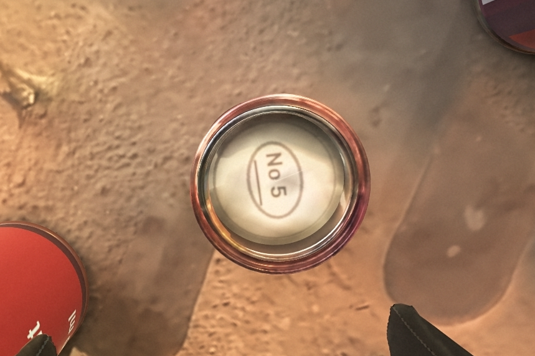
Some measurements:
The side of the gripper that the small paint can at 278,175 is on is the right.
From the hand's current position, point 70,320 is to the left.
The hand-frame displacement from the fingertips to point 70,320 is 3.3 in to the left, 3.6 in down and 3.2 in forward.
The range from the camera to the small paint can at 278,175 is 6.3 in.
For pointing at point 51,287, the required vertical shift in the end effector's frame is down.
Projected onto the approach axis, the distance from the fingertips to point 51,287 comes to 3.2 in.
